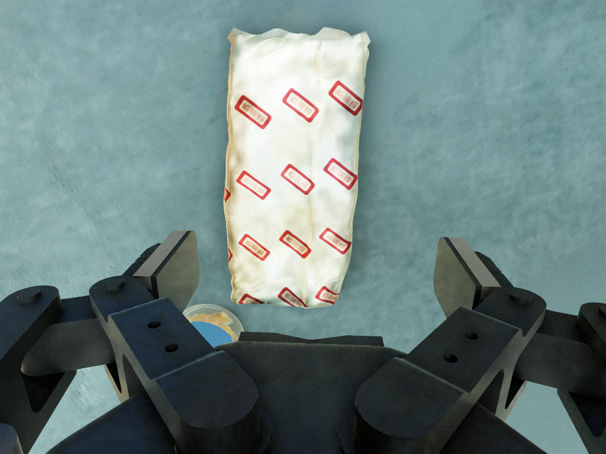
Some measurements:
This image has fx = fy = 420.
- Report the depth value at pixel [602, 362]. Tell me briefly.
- Roughly 87mm.
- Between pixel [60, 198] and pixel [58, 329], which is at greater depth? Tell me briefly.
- Pixel [60, 198].
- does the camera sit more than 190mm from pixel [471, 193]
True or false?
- true
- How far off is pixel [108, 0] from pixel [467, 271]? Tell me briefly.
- Estimated: 232mm.
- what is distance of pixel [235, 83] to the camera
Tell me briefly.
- Approximately 209mm.
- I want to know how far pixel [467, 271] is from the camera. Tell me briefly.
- I'd estimate 118mm.
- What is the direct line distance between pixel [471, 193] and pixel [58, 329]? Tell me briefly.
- 232mm or so.
